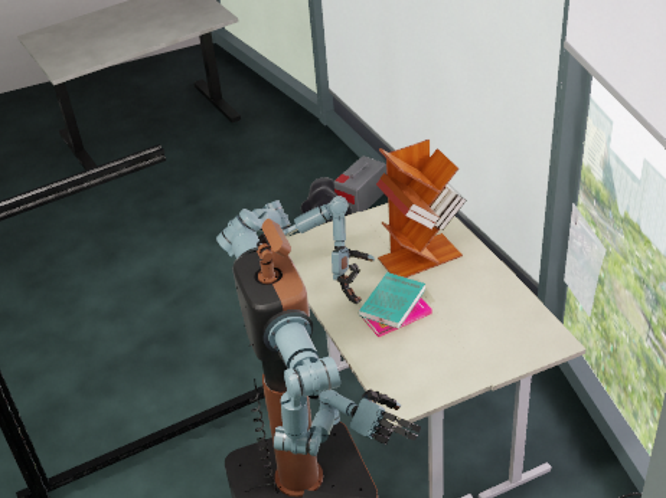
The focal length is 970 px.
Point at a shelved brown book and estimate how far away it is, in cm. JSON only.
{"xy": [404, 190], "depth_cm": 362.0}
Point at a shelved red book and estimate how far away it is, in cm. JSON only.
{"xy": [418, 219], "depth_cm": 357.2}
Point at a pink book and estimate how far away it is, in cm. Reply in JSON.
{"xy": [423, 311], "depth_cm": 367.4}
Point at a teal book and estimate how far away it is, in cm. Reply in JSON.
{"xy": [401, 294], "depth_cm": 371.4}
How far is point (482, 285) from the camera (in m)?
3.793
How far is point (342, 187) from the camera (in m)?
5.426
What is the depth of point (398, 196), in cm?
358.0
